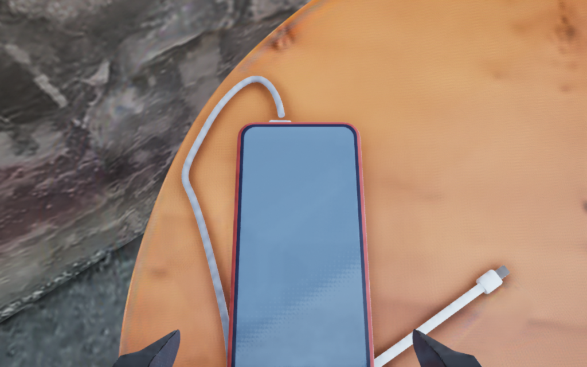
[request] How far in front of the tool tip does the red cased phone at x=313, y=178 sit along the gripper's pointing direction, ignoring sideways offset, in m?
[reply] 0.080 metres more.
[request] From where the fingers are now, what move reaches the light grey charging cable at x=185, y=173? Give all three directions. Use m.
[reply] The fingertips need to go 0.076 metres to the left, 0.052 metres up and 0.120 metres forward.
[request] The red cased phone at x=313, y=178 is the target. How far do I shift sideways and vertically to align, in m?
[reply] Move 0.011 metres to the right and 0.055 metres up.
[request] Tell me how far into the scene the spot at pixel x=493, y=19 sits, measured from the camera. Use m.
[reply] It's 0.371 metres away.
[request] Determine if the end effector, advanced 0.06 metres along its pointing direction, would still be short of the spot at pixel x=477, y=169. Answer yes or no.
[reply] Yes
